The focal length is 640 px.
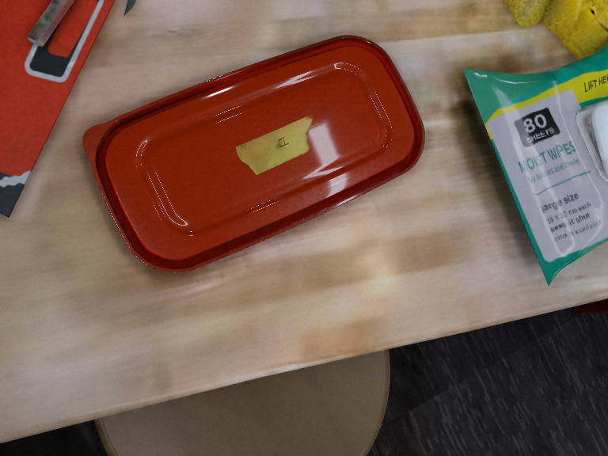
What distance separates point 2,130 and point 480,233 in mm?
354

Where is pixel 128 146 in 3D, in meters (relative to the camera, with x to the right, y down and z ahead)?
(-0.119, -0.055, 0.432)

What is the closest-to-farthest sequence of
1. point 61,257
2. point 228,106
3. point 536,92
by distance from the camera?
point 61,257
point 228,106
point 536,92

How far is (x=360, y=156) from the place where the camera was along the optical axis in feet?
1.559

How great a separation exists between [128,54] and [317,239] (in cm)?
19.0

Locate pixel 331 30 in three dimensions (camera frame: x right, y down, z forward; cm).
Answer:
(2.1, -15.5, 50.2)

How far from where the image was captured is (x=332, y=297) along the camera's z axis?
1.516 feet

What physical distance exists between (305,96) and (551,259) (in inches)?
8.70

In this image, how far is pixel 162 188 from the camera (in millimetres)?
433

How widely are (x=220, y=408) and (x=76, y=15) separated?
429 mm

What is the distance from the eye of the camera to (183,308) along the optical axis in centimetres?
43.4

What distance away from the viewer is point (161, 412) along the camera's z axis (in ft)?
2.229

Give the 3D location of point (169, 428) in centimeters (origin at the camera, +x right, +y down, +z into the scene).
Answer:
(-14.3, 21.3, 67.8)

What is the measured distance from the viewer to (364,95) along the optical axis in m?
0.485

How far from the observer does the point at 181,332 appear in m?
0.431

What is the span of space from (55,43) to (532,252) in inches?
15.36

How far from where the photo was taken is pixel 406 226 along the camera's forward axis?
19.18 inches

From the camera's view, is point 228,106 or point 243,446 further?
point 243,446

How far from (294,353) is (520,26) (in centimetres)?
33.9

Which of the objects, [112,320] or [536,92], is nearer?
[112,320]

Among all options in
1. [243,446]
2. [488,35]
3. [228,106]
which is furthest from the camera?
[243,446]

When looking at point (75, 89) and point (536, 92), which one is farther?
point (536, 92)

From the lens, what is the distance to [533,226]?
0.483 meters
